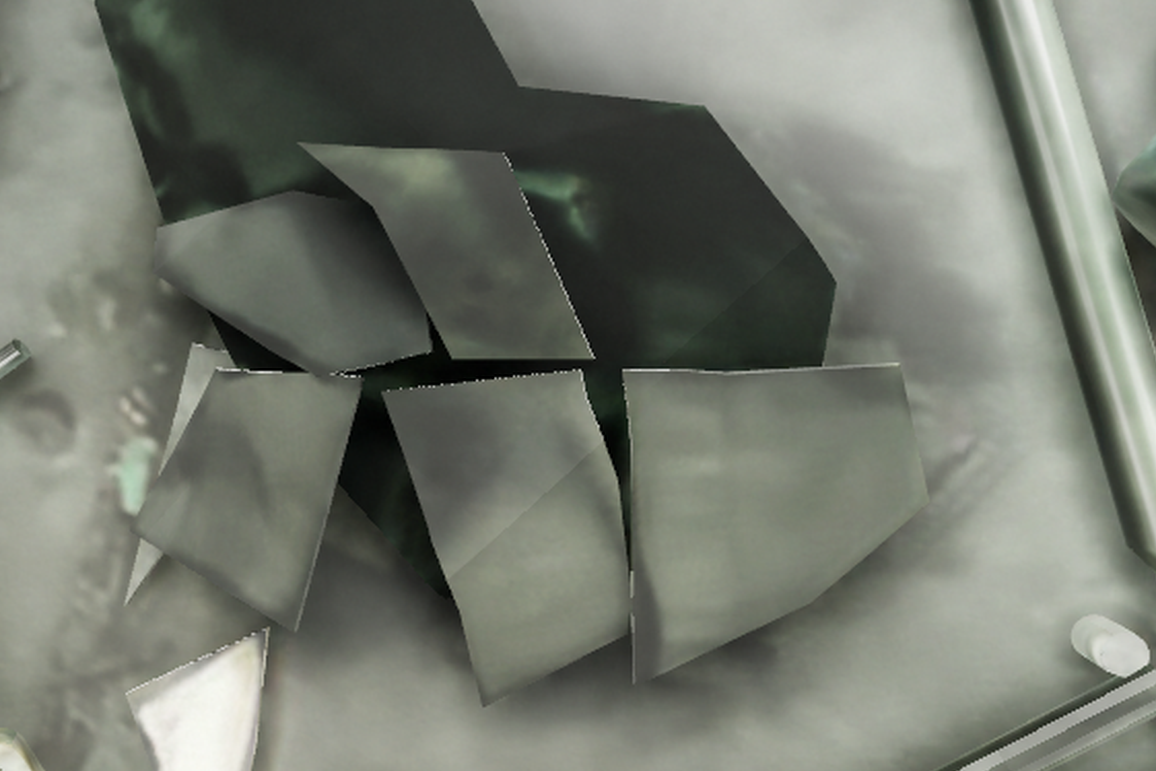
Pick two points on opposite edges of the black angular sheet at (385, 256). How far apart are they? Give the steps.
True span ≈ 12.6 cm
Endpoints: (152, 268), (807, 237)
Span in pixels = sqrt((807 - 152)^2 + (268 - 237)^2) = 656 px
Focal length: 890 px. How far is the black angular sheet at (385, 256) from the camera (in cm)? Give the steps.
Distance from the camera = focal length * true span / span in pixels = 890 * 12.6 / 656 = 17.1 cm
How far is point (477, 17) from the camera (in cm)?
16.8
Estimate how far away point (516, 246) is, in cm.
14.5
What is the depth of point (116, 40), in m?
0.185
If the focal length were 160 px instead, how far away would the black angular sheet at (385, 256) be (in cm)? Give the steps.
Distance from the camera = focal length * true span / span in pixels = 160 * 12.6 / 656 = 3.1 cm
